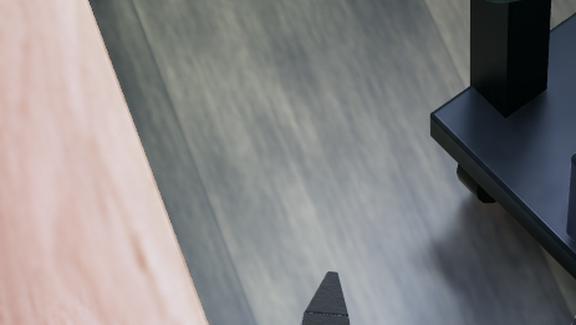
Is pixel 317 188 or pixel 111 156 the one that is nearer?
pixel 111 156

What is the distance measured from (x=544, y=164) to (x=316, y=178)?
0.748 feet

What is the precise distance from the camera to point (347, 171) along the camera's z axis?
192.8 cm

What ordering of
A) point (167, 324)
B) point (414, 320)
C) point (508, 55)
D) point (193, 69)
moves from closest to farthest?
point (167, 324) < point (508, 55) < point (414, 320) < point (193, 69)

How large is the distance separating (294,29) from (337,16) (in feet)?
0.12

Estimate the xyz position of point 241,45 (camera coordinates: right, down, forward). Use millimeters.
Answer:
(-38, -95, 2001)

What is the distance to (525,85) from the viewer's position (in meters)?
1.77

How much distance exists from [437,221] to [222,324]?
0.613 feet

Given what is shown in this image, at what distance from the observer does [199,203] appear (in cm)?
192.0

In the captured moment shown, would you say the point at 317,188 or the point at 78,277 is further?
the point at 317,188

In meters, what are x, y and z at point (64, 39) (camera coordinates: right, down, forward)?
(-0.081, -0.045, 0.889)

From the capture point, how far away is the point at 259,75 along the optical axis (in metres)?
1.98

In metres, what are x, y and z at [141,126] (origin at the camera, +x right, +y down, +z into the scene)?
(-0.117, -0.029, 1.963)

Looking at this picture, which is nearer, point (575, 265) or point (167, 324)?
point (167, 324)

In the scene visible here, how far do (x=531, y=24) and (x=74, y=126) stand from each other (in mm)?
888

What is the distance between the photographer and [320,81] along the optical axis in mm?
1977

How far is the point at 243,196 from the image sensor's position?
1922mm

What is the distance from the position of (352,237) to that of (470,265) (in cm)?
9.4

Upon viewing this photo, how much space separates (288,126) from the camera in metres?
1.96

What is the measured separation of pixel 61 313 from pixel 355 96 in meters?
1.15

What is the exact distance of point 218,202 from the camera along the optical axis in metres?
1.92

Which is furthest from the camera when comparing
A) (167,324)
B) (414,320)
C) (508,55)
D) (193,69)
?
(193,69)

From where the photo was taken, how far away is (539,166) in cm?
176.6
